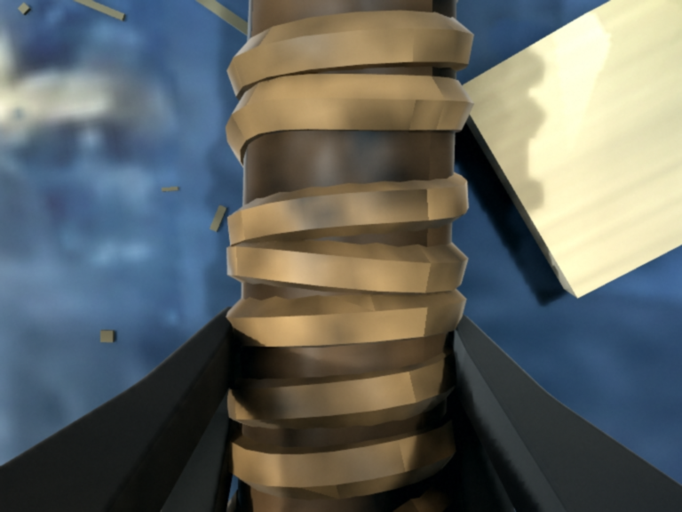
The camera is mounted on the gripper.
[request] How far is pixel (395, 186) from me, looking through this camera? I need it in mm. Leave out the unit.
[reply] 94
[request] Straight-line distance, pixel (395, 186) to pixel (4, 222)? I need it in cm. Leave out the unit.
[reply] 10
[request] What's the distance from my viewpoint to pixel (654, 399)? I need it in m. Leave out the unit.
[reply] 0.14
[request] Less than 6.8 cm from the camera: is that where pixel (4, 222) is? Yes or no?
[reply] no
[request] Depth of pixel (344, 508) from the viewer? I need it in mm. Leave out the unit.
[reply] 96
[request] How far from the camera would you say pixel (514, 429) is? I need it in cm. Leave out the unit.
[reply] 7
